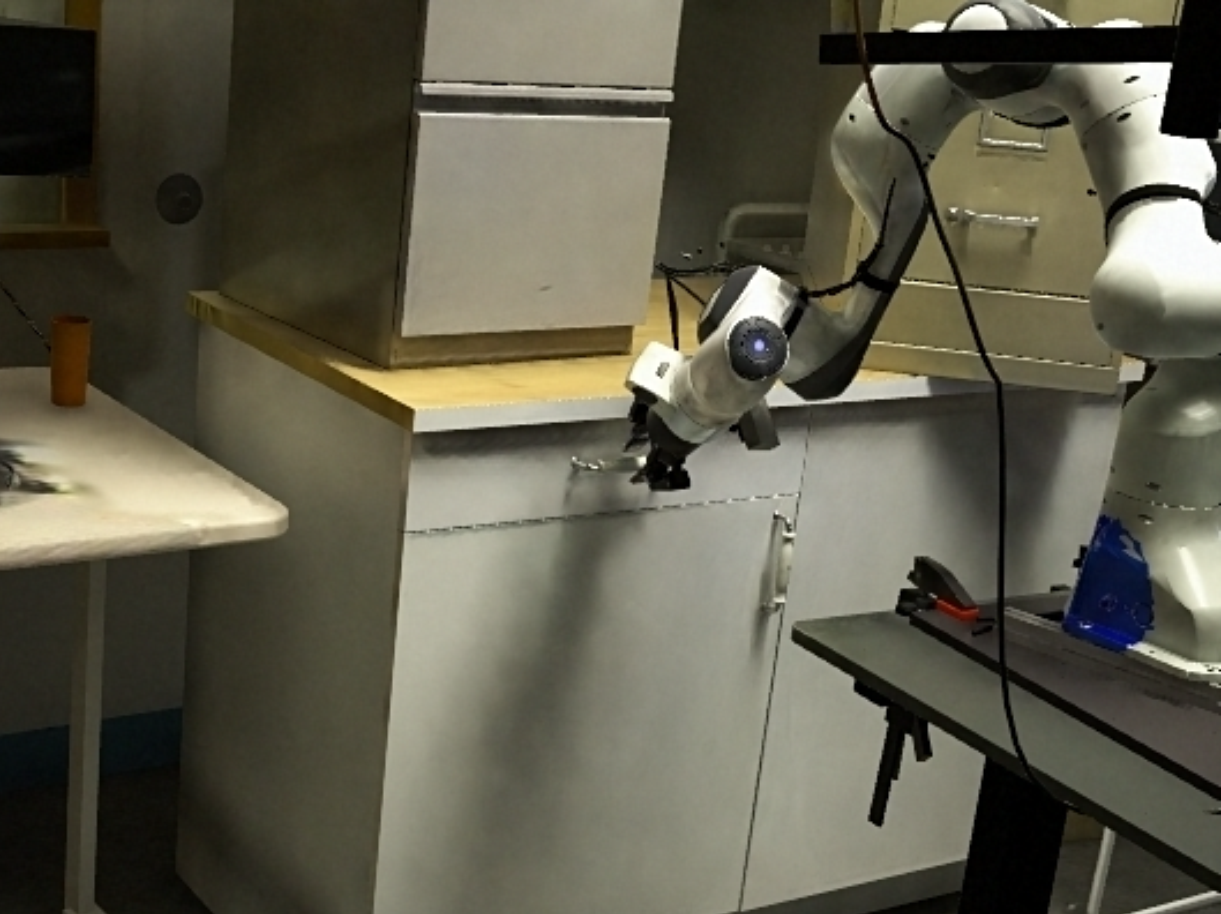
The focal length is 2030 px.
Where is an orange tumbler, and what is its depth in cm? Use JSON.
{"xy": [72, 356], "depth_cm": 285.1}
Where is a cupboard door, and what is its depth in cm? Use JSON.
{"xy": [513, 748], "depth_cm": 258.9}
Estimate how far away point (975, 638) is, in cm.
205.6
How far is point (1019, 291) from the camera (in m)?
2.69
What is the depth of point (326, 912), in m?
2.67
